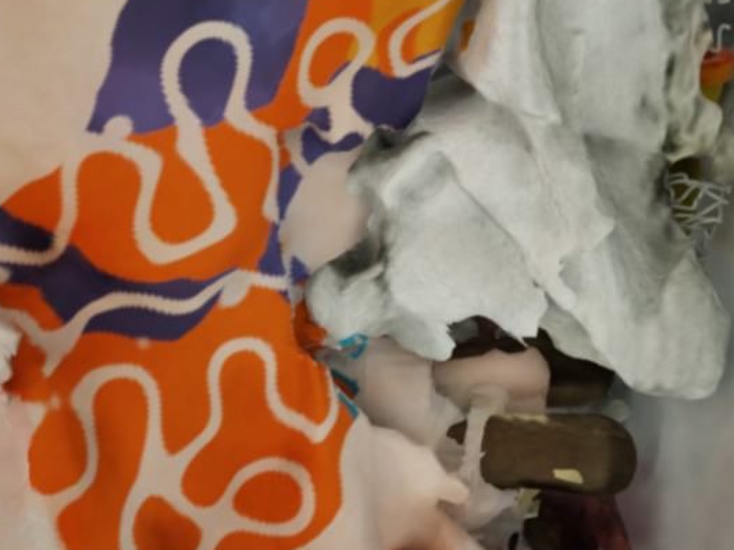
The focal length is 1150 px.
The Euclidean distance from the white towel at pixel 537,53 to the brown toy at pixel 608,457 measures 12 centimetres.
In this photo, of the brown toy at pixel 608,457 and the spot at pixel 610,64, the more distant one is the brown toy at pixel 608,457.
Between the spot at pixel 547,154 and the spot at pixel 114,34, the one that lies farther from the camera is the spot at pixel 547,154.
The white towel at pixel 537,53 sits 25 centimetres from the camera.
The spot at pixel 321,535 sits 27 centimetres from the camera.
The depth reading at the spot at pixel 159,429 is 26 centimetres.
